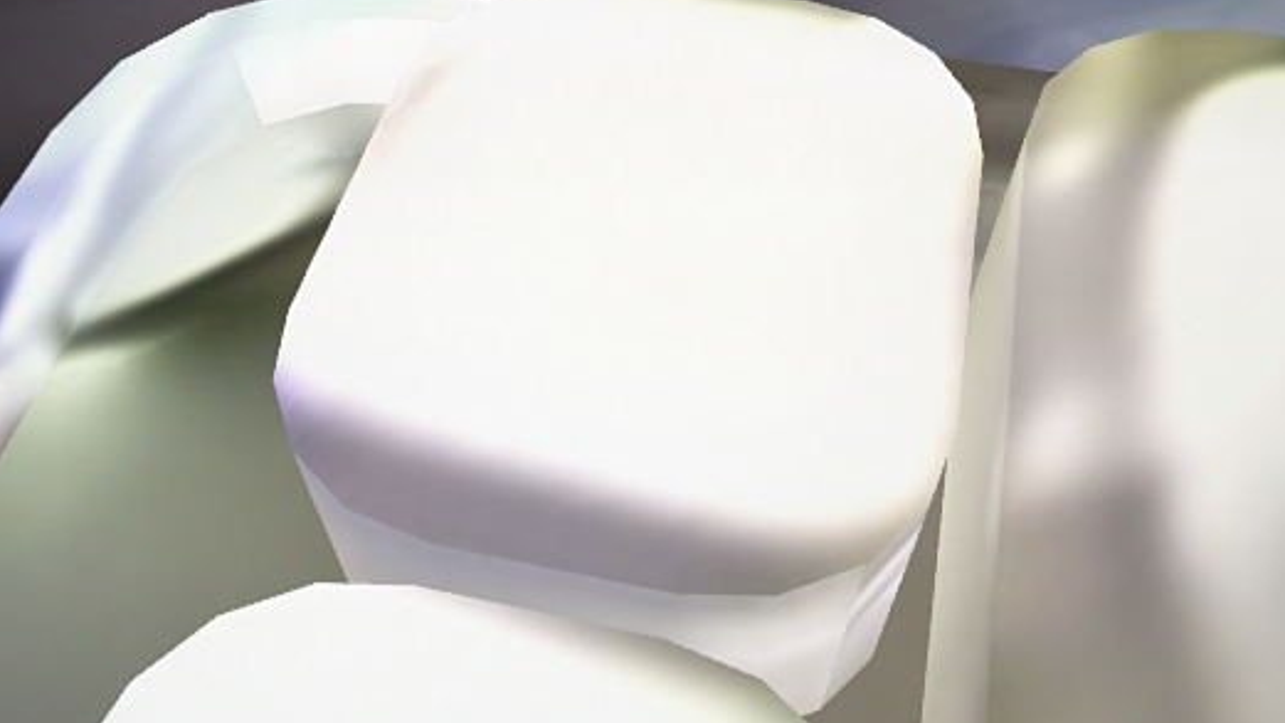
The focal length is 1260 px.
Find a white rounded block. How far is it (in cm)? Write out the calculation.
Pixel: (731, 270)
Edges: (333, 219), (959, 402)
Size in the image = sqrt((959 - 333)^2 + (402 - 219)^2) = 652 px
True size: about 6.0 cm
Depth = focal length * true size / size in the image = 1260 * 6.0 / 652 = 11.6 cm
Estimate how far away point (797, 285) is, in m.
0.115
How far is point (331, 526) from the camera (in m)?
0.114
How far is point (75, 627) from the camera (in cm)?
13.3
